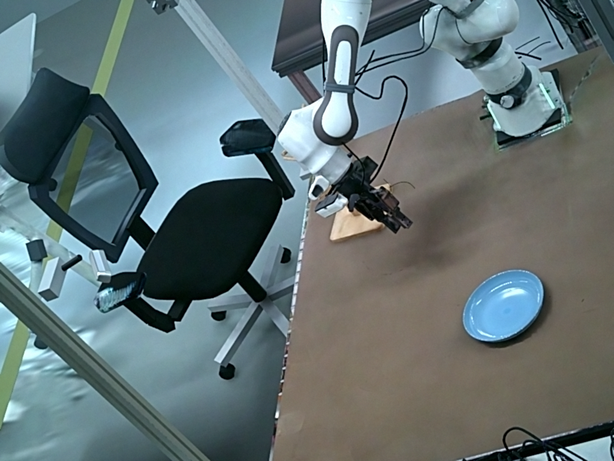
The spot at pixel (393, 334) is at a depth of 3.1 m.
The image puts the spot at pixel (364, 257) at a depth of 3.4 m.
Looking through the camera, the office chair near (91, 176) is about 4.4 m away.
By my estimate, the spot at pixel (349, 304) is 3.3 m from the camera.
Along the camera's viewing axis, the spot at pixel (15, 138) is 4.1 m out.
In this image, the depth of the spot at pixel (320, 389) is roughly 3.1 m.
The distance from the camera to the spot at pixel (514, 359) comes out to 2.8 m.
